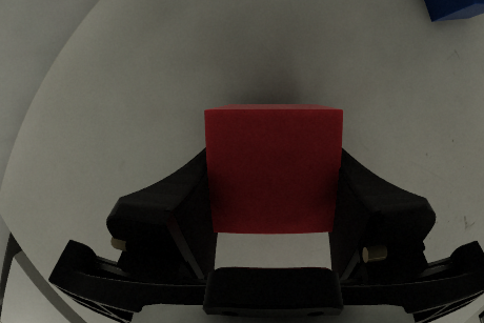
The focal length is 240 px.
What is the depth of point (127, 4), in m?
0.138
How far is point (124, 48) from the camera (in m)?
0.143
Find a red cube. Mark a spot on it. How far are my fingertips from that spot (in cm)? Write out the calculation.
Where the fingertips would meet: pixel (273, 154), depth: about 12.2 cm
Red cube: pixel (289, 178), depth: about 8.6 cm
Ahead = object depth - fingertip depth = 8.6 - 12.2 = -3.6 cm
Right of the fingertips: about 0.6 cm
Down from the fingertips: about 0.5 cm
Total distance = sqrt(ahead^2 + right^2 + down^2) = sqrt((-3.6)^2 + 0.6^2 + 0.5^2) = 3.7 cm
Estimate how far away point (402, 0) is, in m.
0.140
